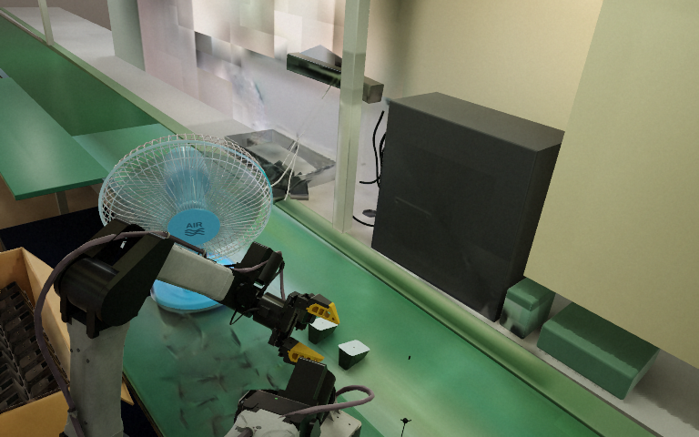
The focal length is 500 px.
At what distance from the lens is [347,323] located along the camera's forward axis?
1.18m

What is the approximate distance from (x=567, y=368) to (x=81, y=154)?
5.978 ft

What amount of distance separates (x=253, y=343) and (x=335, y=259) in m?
0.41

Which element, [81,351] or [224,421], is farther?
[224,421]

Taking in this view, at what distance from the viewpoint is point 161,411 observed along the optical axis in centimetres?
91.7

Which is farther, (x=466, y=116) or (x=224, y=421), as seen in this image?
(x=466, y=116)

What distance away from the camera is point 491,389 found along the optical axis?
1028mm

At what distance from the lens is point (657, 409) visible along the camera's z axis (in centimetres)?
100.8

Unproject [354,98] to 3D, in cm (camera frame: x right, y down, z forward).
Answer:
(1.3, -32.0, 133.3)

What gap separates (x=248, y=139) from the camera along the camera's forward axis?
2098 millimetres

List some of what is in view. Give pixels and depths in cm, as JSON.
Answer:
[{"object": "dock", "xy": [346, 359], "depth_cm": 102.9}, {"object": "blue desk fan", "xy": [215, 218], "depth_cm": 98.8}]

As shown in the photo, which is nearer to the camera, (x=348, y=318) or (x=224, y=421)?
(x=224, y=421)

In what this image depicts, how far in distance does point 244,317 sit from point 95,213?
4.602ft

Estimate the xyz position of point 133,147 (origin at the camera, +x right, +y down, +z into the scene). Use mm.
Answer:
(-883, -292, 2037)

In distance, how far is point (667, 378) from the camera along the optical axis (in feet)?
3.57

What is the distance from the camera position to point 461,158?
1137 mm

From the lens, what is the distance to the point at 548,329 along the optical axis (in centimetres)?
110.1

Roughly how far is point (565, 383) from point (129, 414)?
1.13m
